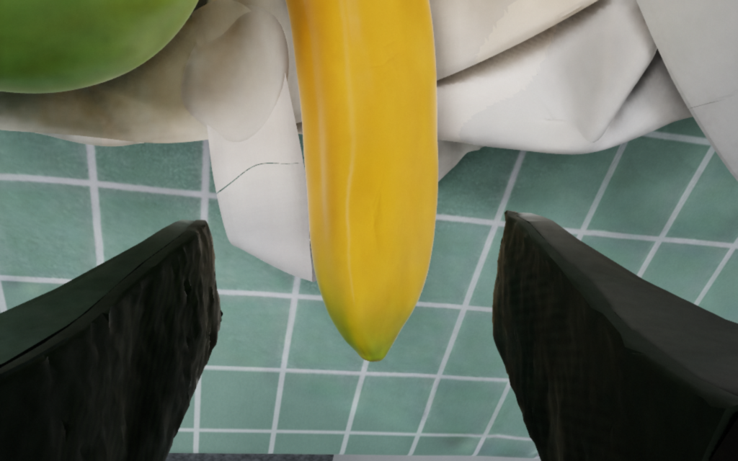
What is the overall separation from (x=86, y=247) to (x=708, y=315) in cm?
21.4

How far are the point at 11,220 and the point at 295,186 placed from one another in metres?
0.119

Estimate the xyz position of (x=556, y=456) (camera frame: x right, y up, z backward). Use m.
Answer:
(0.028, -0.034, -0.086)

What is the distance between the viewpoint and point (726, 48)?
124 millimetres

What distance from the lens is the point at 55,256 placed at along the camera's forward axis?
22.3 cm

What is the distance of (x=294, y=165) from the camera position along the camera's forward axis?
16.2 centimetres

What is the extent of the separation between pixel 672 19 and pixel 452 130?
0.060 m

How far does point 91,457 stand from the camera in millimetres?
70

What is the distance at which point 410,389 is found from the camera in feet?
0.964

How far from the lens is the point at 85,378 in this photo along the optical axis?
6.7cm

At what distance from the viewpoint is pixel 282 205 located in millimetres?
166

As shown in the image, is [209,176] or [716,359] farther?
[209,176]

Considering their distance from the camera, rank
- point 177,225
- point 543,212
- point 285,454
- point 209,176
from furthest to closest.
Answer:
1. point 285,454
2. point 543,212
3. point 209,176
4. point 177,225

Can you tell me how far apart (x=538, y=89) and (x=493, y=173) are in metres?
0.069

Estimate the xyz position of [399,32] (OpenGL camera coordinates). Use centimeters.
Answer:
(0.7, 4.6, -13.2)

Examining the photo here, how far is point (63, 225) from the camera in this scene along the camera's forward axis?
215 mm
